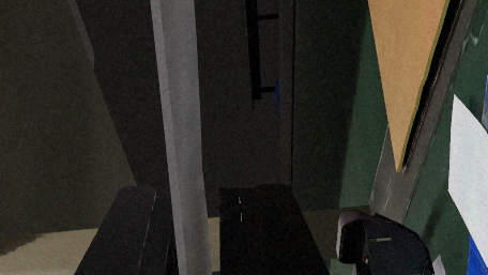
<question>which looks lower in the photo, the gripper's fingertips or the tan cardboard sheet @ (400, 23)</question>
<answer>The gripper's fingertips</answer>
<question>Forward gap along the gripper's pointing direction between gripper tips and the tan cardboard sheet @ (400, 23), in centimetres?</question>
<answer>About 41.8 centimetres</answer>
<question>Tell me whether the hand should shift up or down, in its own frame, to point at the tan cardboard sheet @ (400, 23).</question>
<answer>Down</answer>
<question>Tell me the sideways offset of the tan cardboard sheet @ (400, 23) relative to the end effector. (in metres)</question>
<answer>Right 0.136 metres</answer>
